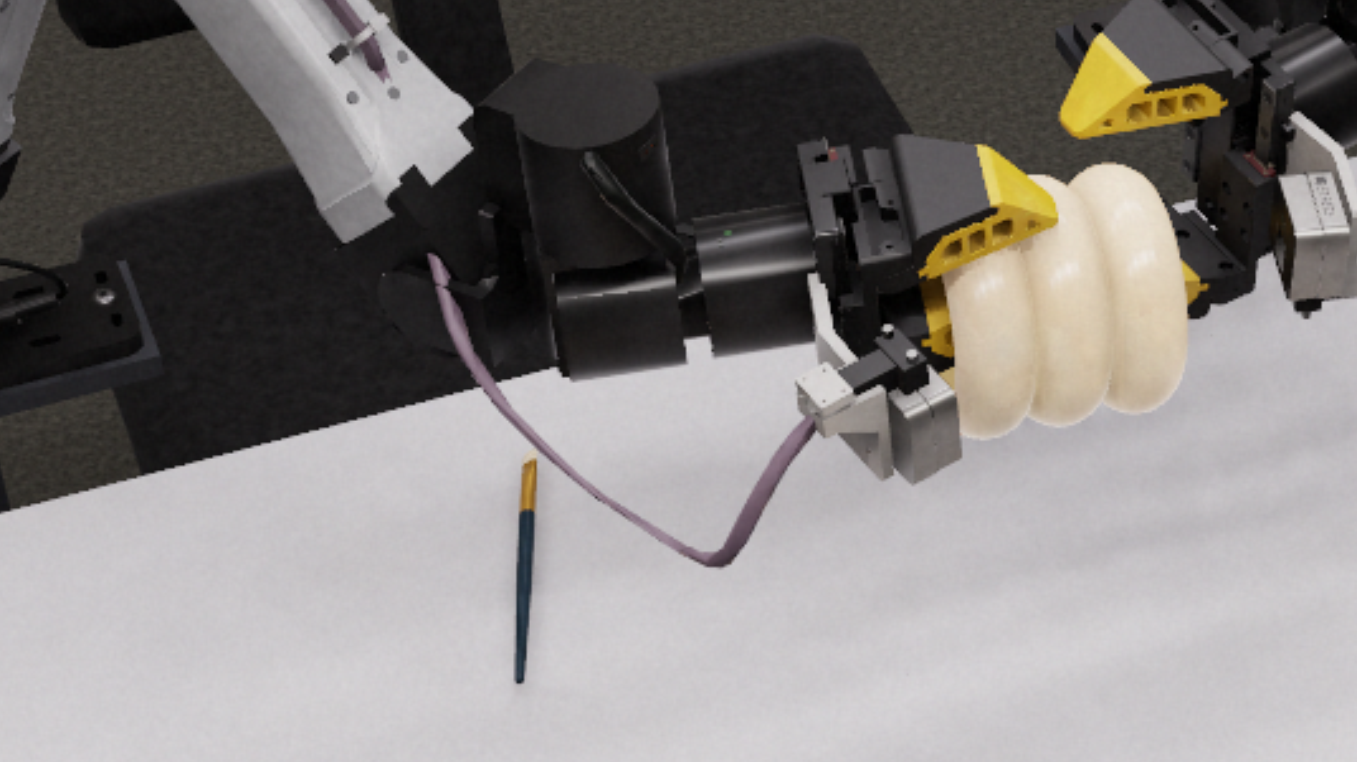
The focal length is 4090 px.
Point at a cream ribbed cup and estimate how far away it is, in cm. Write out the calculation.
Location: (1112, 274)
Endpoints: (949, 317), (1184, 277)
Size in pixels = √((1184 - 949)² + (317 - 277)²) = 238 px
Real size ≈ 9.7 cm
Depth = focal length × real size / size in pixels = 4090 × 9.7 / 238 = 166.7 cm
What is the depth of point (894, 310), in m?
1.645
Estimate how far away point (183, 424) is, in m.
2.219
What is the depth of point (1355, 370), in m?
1.933
